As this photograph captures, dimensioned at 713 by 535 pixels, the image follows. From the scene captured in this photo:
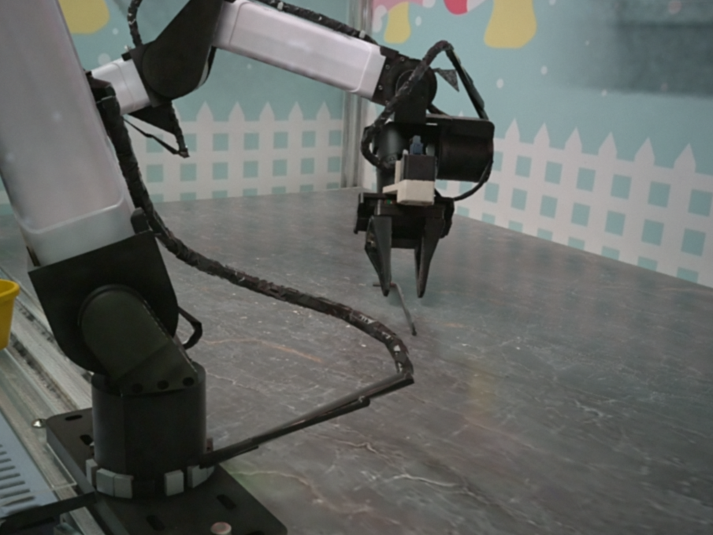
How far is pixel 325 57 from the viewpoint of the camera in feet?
3.00

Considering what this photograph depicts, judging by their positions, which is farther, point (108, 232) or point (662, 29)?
point (662, 29)

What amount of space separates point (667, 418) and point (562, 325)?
21.1 cm

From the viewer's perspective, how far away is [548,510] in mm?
516

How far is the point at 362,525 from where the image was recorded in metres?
0.49

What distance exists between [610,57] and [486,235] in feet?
0.95

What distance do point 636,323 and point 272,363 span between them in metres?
0.39

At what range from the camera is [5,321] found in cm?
70.1

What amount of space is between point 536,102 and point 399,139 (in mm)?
410

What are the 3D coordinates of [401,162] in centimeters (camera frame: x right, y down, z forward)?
(4.4, -10.3, 84.6)

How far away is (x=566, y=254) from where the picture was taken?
1145 mm

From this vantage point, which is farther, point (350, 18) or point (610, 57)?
point (350, 18)

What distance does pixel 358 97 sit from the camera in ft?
5.26

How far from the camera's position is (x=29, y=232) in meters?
0.41

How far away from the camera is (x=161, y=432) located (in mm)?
459

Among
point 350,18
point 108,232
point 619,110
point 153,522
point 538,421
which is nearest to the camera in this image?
point 108,232

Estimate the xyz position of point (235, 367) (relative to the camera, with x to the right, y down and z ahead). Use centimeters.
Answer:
(-10.0, 8.2, 70.4)

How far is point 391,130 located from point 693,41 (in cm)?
40.9

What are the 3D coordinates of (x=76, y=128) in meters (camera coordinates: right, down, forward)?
(-0.135, -0.067, 0.411)

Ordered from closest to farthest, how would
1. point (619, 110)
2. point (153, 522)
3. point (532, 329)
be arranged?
1. point (153, 522)
2. point (532, 329)
3. point (619, 110)

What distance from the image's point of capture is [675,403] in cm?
68.3

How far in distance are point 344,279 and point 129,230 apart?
1.841ft

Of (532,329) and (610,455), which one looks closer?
(610,455)
